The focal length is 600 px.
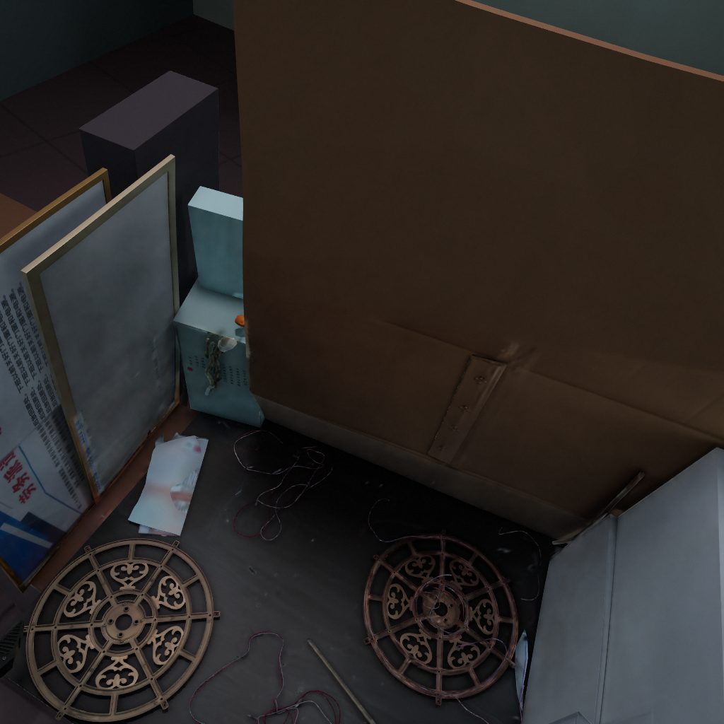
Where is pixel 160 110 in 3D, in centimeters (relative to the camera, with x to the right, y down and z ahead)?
(-27.2, -33.9, 80.8)

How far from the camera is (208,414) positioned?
1175 millimetres

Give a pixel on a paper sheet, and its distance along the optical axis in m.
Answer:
[169, 488], 1.057 m

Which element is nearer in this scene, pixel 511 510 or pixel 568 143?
pixel 568 143

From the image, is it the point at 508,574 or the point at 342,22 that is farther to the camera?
the point at 508,574

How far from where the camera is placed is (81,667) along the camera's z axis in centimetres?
86.3

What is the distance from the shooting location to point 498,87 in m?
0.481

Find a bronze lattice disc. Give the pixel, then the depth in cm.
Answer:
(137,615), 92.1 cm

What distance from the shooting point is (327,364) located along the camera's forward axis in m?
0.886

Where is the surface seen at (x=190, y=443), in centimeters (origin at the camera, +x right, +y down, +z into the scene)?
(-31.8, 15.1, 111.2)

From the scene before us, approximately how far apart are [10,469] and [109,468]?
0.267 meters

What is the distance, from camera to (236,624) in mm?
942

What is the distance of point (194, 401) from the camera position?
45.28 inches

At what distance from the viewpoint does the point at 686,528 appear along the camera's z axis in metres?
0.723

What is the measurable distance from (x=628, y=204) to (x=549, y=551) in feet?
2.517

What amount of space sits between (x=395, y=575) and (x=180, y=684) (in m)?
0.370

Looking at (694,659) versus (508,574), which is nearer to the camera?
(694,659)

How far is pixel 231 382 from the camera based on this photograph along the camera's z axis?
1.067 metres

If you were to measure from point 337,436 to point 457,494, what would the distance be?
251 millimetres

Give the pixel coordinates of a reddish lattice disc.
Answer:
(428,616)

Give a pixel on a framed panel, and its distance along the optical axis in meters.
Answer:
(133, 367), 0.925 meters
